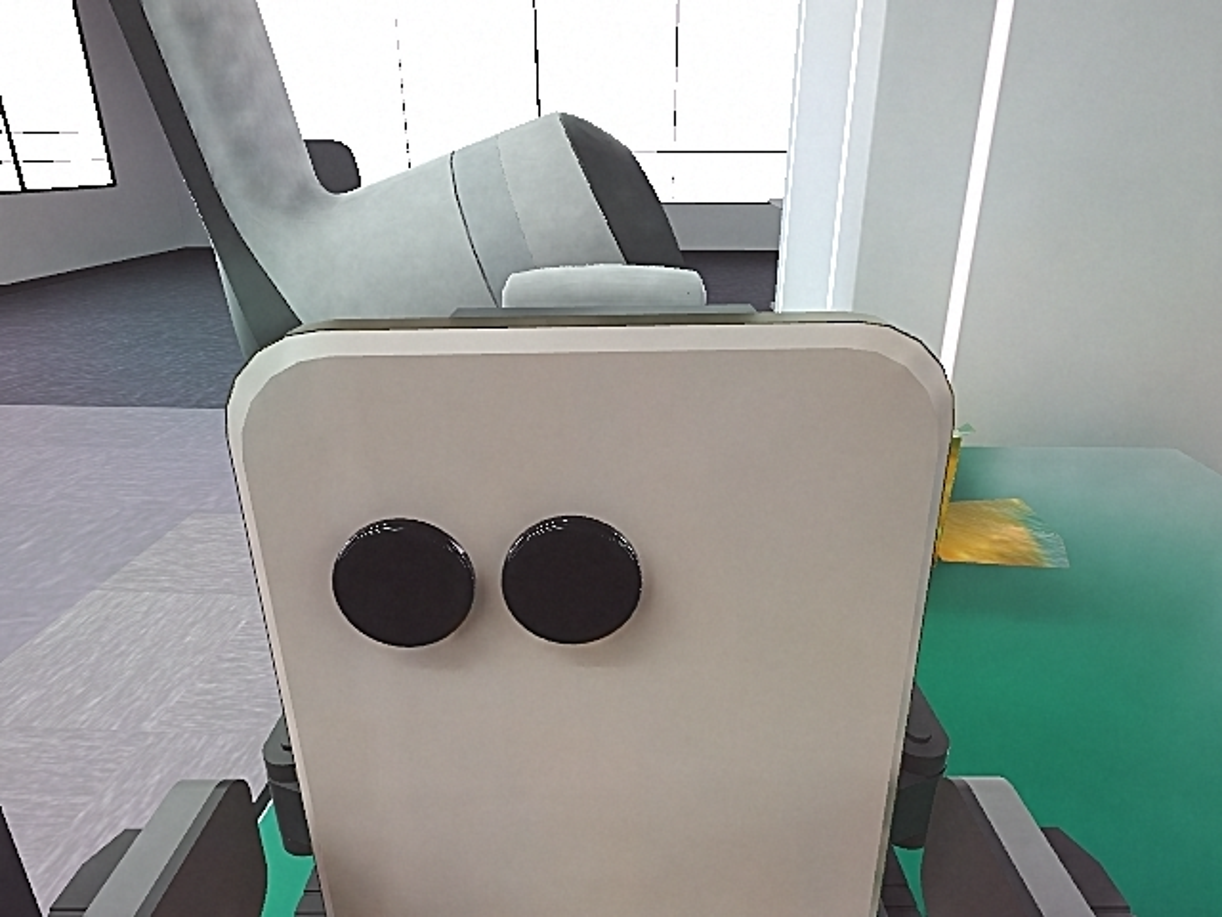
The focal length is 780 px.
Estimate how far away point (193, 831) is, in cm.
8.5
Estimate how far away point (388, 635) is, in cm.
8.4
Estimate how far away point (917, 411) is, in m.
0.08
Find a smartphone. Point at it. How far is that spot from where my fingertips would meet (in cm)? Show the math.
Where the fingertips would meet: pixel (594, 794), depth ≈ 10.4 cm
Smartphone: pixel (676, 650), depth ≈ 8.8 cm
Forward = object depth - fingertip depth = 8.8 - 10.4 = -1.6 cm
Right of the fingertips ≈ 1.0 cm
Down from the fingertips ≈ -2.3 cm
Straight-line distance = √(forward² + right² + down²) = √((-1.6)² + 1.0² + (-2.3)²) = 3.0 cm
